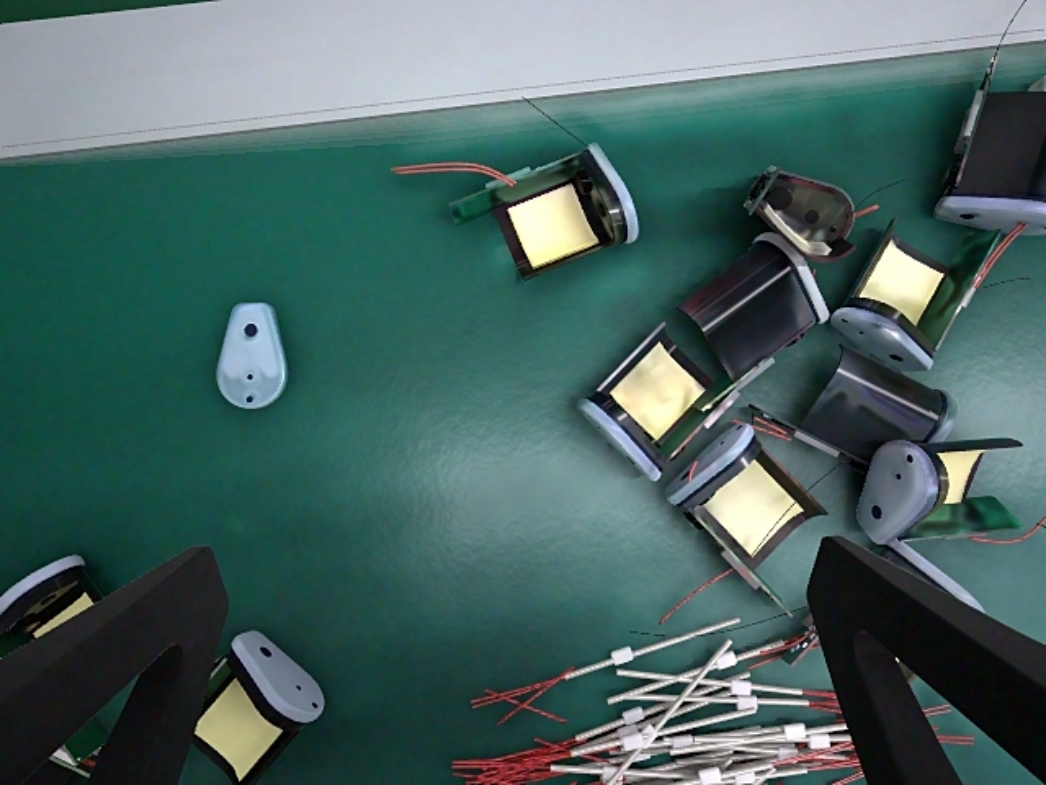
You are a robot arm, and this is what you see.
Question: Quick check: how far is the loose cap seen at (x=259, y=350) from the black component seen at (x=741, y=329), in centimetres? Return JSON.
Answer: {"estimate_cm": 16.0}

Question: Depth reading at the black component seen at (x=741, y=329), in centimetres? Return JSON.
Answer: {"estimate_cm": 20.7}

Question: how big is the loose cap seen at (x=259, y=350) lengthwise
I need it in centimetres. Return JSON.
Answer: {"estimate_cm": 3.6}

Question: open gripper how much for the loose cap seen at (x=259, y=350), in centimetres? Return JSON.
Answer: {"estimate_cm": 2.2}

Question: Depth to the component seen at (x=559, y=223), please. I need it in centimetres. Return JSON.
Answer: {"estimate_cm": 22.3}

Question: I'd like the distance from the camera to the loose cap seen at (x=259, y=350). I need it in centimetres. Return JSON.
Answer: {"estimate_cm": 21.7}

